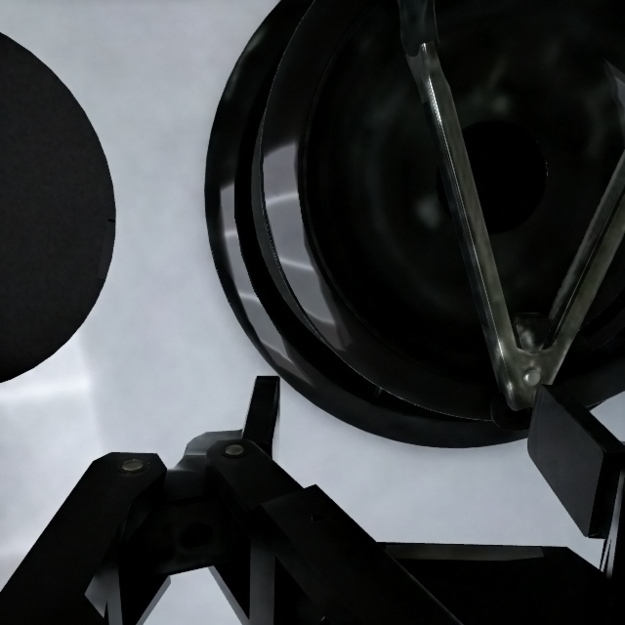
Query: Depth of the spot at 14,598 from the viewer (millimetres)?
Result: I'd say 77 millimetres.
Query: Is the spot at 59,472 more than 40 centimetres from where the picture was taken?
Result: no
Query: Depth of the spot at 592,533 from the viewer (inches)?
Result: 5 inches, roughly.
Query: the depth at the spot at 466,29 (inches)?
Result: Roughly 9 inches.
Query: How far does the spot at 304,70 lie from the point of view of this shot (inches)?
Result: Around 8 inches.
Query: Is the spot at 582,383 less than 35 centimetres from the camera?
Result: yes
